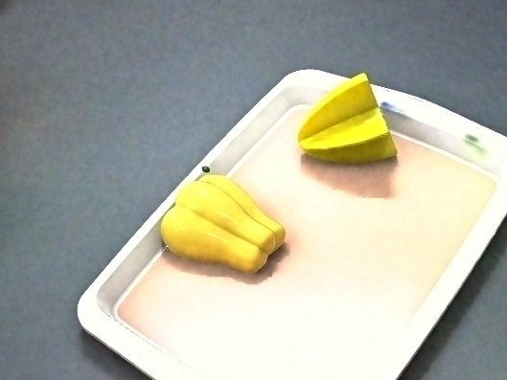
### Estimate the yellow toy food at 348,122's real width, not how big it looks in the image. Give it in cm.
about 4.7 cm

### please estimate depth for the yellow toy food at 348,122
Give it in cm.
about 61.7 cm

